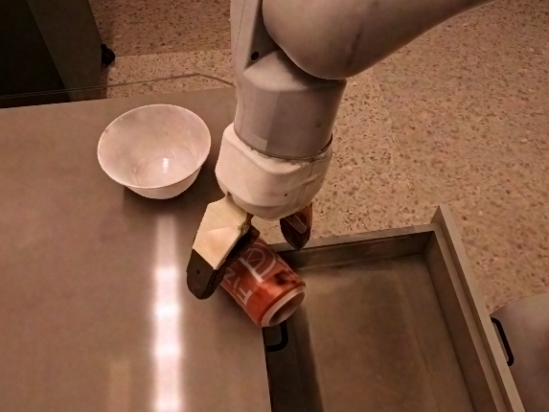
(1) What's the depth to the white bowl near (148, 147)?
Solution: 24.9 inches
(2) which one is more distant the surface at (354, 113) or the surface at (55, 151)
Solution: the surface at (354, 113)
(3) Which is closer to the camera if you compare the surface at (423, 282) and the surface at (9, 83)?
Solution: the surface at (423, 282)
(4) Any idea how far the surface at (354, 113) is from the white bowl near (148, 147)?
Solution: 54.5 inches
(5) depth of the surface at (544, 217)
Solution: 64.6 inches
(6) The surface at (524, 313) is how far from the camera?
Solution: 45.4 inches
